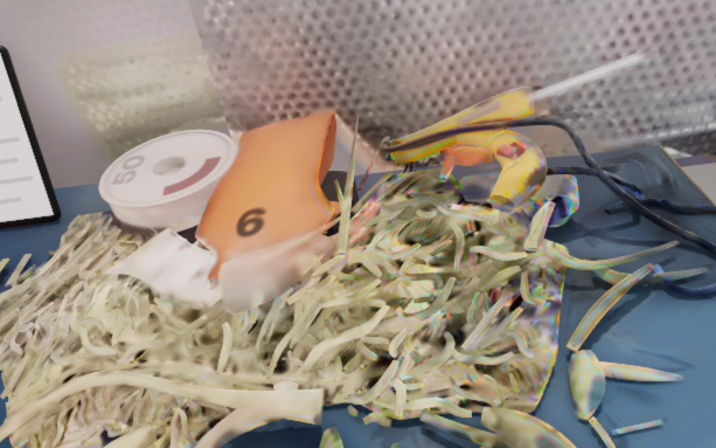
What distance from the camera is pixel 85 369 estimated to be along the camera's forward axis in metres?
0.313

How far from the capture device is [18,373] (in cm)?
32.5

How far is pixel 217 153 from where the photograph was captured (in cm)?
42.8

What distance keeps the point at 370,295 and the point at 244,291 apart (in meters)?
0.078

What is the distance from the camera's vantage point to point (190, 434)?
0.289 m

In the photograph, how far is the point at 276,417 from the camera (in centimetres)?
27.5

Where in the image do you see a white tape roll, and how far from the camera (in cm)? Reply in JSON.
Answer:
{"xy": [136, 194], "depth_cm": 39.7}

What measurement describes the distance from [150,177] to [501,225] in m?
0.278

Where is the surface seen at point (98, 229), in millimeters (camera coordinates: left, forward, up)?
(221, 436, -5)

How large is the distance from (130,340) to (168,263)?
55mm

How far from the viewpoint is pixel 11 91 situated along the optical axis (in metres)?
0.448

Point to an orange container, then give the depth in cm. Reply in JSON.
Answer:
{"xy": [268, 255], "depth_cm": 32.3}

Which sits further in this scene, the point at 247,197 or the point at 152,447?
the point at 247,197

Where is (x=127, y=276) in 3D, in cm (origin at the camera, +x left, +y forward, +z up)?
(16.6, 36.9, -3.8)

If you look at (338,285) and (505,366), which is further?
(338,285)

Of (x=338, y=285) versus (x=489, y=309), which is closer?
(x=489, y=309)

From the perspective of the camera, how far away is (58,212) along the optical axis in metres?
0.483

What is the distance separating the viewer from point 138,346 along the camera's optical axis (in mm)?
315

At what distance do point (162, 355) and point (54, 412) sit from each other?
2.65 inches
